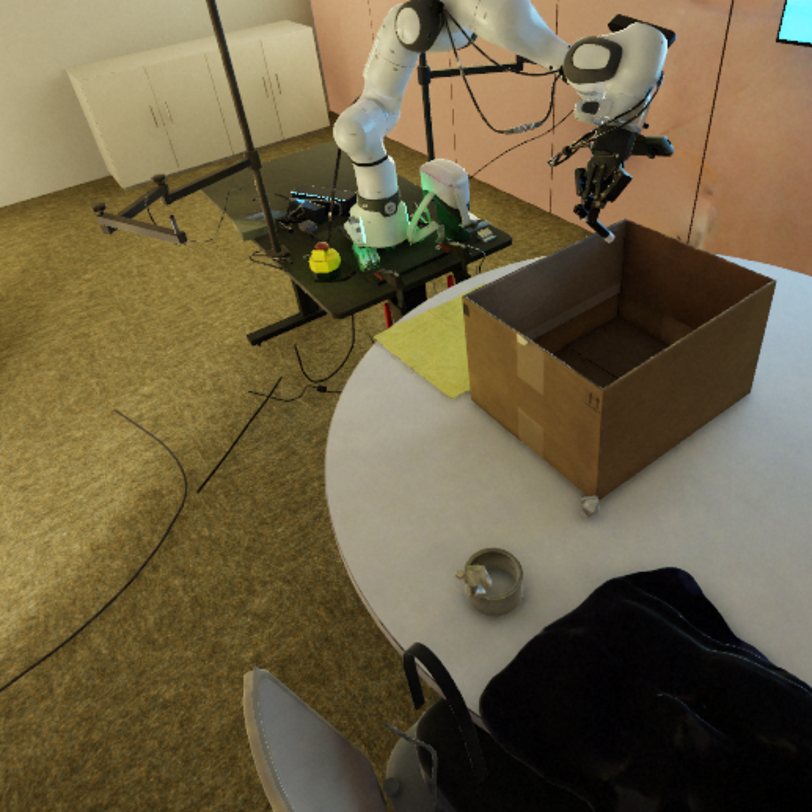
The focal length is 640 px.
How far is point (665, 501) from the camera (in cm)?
113.1
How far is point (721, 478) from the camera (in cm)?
116.1
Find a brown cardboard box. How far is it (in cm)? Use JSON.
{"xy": [611, 327], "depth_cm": 152.1}
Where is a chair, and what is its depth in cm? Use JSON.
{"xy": [313, 749], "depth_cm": 80.8}
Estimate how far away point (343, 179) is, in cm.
234.2
